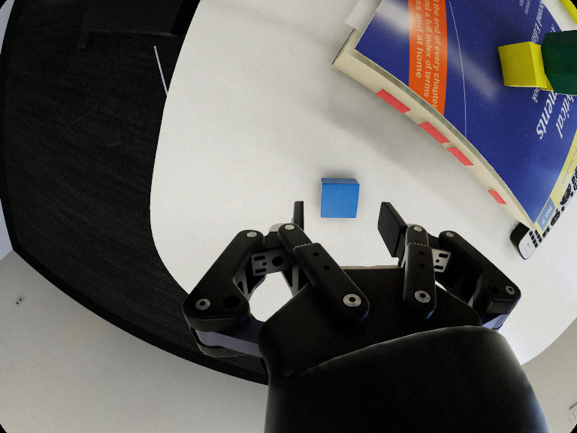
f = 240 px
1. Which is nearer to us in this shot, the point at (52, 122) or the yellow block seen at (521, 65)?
yellow block seen at (521, 65)
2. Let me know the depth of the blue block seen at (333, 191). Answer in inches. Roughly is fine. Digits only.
7
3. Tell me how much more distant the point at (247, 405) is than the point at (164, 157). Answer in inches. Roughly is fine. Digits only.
49
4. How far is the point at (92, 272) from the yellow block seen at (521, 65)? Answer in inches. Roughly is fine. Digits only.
82
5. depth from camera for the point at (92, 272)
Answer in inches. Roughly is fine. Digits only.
53
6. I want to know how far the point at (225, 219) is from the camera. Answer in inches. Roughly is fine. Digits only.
8
